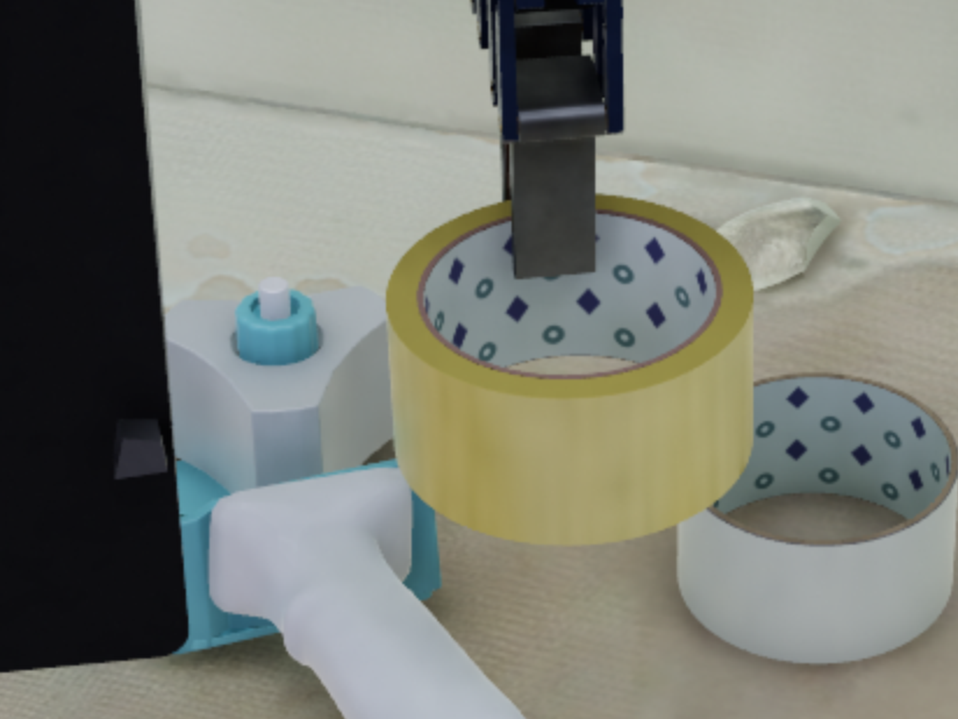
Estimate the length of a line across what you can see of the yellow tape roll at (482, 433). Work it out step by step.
Physical size ~ 9.4 cm
Edge pixels: (391, 382), (753, 359)
Size in the image = sqrt((753 - 391)**2 + (382 - 359)**2) = 363 px
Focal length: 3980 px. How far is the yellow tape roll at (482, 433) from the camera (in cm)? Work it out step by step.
Depth = focal length * physical size / size in the image = 3980 * 9.4 / 363 = 103.1 cm
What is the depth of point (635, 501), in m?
1.02
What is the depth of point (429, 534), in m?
1.14
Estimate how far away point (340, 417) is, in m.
1.18
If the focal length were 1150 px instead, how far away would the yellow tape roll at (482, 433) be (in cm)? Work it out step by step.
Depth = focal length * physical size / size in the image = 1150 * 9.4 / 363 = 29.8 cm
